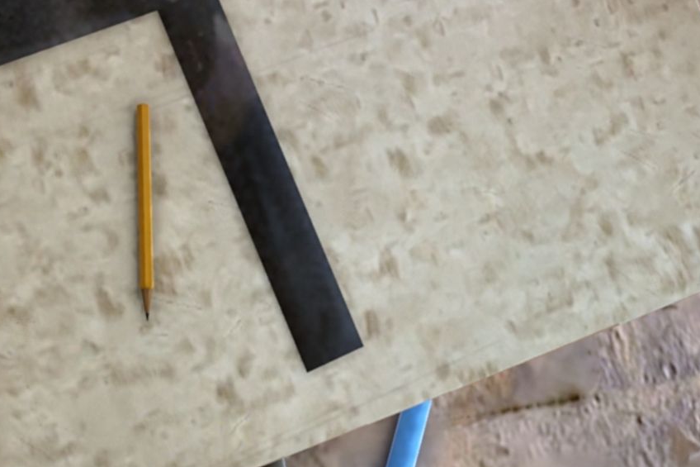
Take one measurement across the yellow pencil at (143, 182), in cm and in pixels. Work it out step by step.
Real span: about 11.8 cm
Edges: (142, 103), (147, 321)
Span in the image = sqrt((147 - 142)^2 + (321 - 103)^2) = 218 px
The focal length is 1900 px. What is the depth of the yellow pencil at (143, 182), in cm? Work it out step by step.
Depth = focal length * real span / span in the image = 1900 * 11.8 / 218 = 102.8 cm
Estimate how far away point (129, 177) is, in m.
1.035
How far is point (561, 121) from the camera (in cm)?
115.5
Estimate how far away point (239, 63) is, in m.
1.078
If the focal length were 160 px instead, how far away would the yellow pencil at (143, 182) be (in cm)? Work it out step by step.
Depth = focal length * real span / span in the image = 160 * 11.8 / 218 = 8.7 cm
